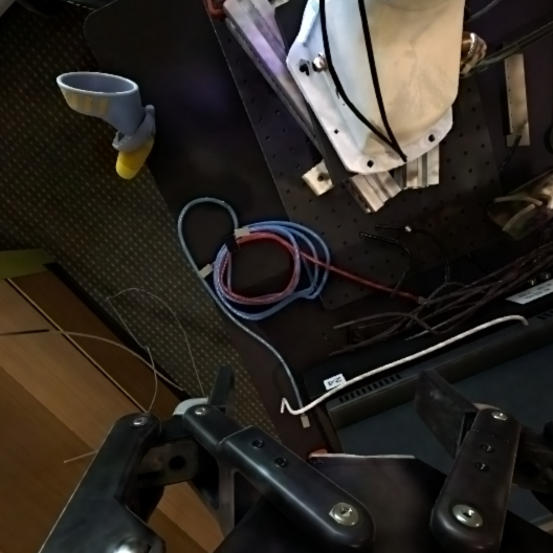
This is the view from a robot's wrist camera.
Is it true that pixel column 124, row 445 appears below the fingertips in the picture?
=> yes
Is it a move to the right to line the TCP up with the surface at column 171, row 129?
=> no
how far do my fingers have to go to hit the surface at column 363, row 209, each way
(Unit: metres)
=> right: 0.113; up: 0.096; forward: 0.338
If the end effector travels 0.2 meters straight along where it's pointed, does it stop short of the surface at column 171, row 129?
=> yes
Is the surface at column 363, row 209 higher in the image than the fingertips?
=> yes
